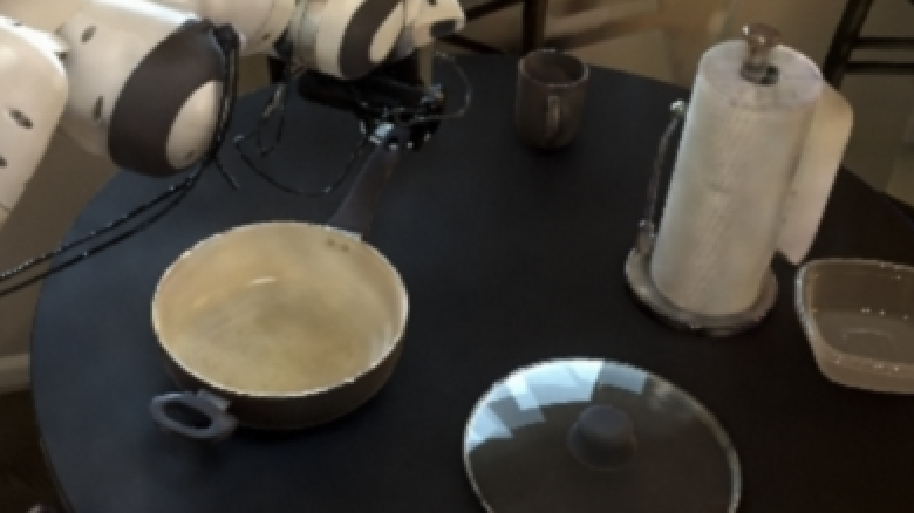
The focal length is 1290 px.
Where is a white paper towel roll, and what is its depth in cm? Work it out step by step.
Pixel: (753, 216)
Edge pixels: (721, 316), (787, 47)
Size in the image = sqrt((787 - 721)^2 + (316 - 47)^2) = 277 px
True size: about 30.2 cm
Depth = focal length * true size / size in the image = 1290 * 30.2 / 277 = 140.6 cm
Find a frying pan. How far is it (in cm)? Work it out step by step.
Pixel: (296, 352)
Edge pixels: (159, 283), (405, 287)
Size in the image = sqrt((405 - 159)^2 + (287 - 283)^2) = 246 px
True size: about 26.1 cm
Depth = focal length * true size / size in the image = 1290 * 26.1 / 246 = 136.9 cm
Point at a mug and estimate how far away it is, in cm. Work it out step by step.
Pixel: (556, 115)
Edge pixels: (548, 147), (554, 49)
Size in the image = sqrt((554 - 548)^2 + (147 - 49)^2) = 98 px
True size: about 12.9 cm
Depth = focal length * true size / size in the image = 1290 * 12.9 / 98 = 169.8 cm
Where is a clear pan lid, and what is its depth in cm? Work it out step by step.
Pixel: (596, 495)
Edge pixels: (464, 466), (738, 466)
Size in the image = 738 - 464 = 274 px
True size: about 26.6 cm
Depth = focal length * true size / size in the image = 1290 * 26.6 / 274 = 125.2 cm
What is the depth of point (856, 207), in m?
1.601
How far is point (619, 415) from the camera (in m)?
1.232
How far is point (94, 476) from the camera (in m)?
1.240
